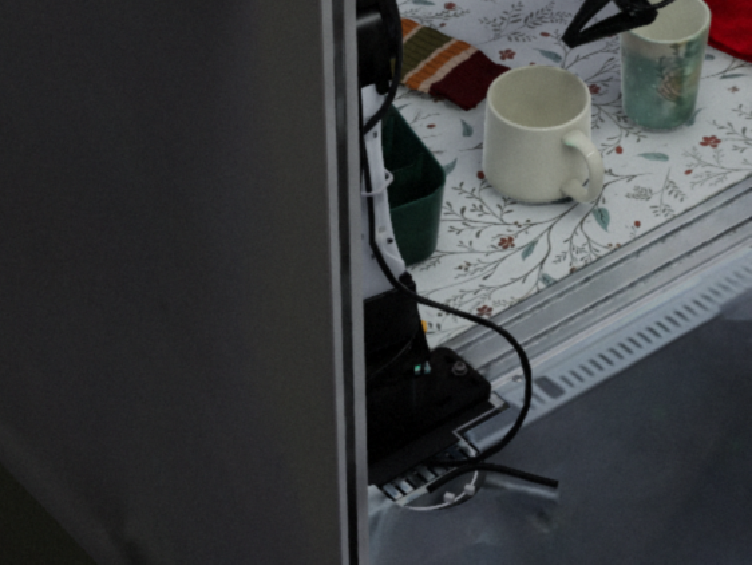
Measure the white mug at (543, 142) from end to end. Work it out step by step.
True size ≈ 12.7 cm
Edges: (542, 201), (546, 65)
Size in pixels = sqrt((546 - 542)^2 + (201 - 65)^2) = 136 px
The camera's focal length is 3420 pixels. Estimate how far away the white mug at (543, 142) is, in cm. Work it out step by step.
Distance from the camera = focal length * true size / size in pixels = 3420 * 12.7 / 136 = 319.4 cm
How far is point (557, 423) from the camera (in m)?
2.901
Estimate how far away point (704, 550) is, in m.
2.790
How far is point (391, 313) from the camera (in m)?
2.820
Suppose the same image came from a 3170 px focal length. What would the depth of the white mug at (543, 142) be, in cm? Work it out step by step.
Distance from the camera = focal length * true size / size in pixels = 3170 * 12.7 / 136 = 296.0 cm
